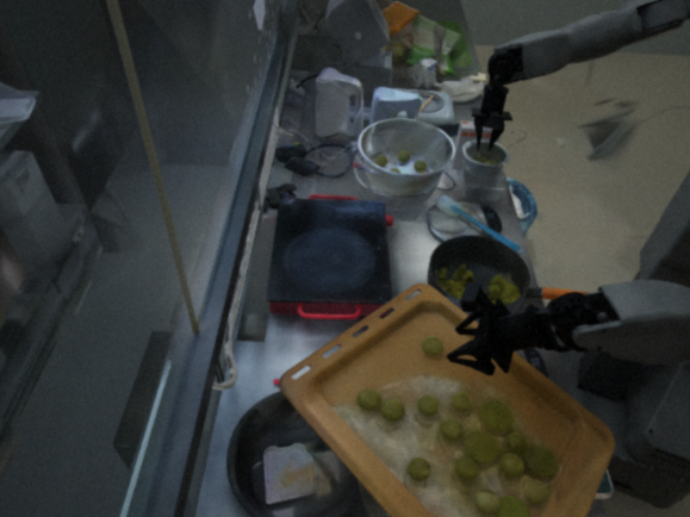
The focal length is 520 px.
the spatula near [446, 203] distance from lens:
1.4 m
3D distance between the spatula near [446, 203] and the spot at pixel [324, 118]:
0.5 m
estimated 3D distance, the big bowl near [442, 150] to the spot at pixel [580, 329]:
0.8 m
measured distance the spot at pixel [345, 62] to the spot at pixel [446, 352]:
1.0 m
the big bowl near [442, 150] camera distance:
1.4 m
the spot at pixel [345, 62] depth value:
1.6 m
